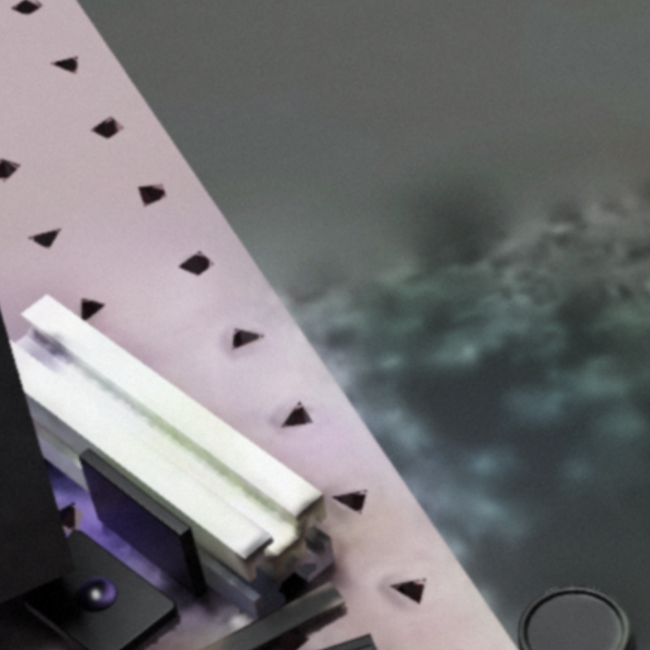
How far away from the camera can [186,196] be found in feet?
1.887

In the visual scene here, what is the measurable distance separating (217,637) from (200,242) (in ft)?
0.346

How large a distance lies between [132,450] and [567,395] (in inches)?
3.80

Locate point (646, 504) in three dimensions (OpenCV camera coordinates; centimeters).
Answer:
(6.3, 3.5, 51.8)

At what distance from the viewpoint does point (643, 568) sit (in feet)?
1.666

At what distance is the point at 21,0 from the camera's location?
62.8 centimetres

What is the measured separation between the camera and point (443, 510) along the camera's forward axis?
1.717 ft

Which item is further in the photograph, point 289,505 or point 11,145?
point 11,145

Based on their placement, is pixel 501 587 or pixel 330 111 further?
pixel 330 111

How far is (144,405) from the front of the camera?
506mm

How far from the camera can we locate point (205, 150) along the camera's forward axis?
0.603m

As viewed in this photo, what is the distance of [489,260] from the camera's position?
1.867 ft

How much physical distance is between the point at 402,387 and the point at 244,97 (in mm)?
101

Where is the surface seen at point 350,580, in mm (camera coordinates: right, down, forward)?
(5, 49, 498)

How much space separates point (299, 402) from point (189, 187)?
70 mm

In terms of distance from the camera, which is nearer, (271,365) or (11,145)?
(271,365)

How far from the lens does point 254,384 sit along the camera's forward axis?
53.5cm
